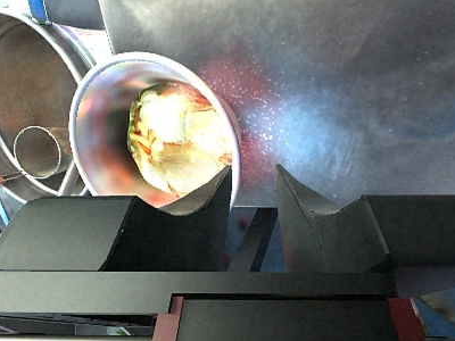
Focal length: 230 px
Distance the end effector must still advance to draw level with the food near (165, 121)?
2.4 in or so.

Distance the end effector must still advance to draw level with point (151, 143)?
2.0 in or so.

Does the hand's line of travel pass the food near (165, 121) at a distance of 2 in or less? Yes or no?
No.

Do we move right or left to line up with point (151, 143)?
I'm going with left.

